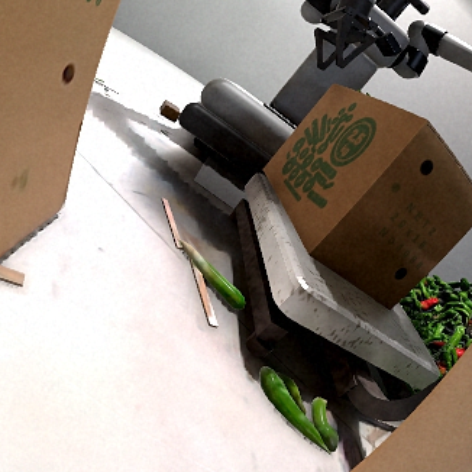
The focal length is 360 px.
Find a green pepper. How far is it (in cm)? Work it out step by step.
Location: (226, 290)
Endpoints: (181, 244), (244, 308)
Size in pixels = sqrt((244 - 181)^2 + (308 - 244)^2) = 90 px
Real size ≈ 11.0 cm
Distance = focal length * real size / size in pixels = 360 * 11.0 / 90 = 44.0 cm
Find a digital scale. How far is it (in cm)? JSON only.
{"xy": [323, 309], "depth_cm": 33.5}
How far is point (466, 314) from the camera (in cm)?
83.6
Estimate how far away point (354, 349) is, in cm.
36.9
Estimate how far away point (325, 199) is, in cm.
43.1
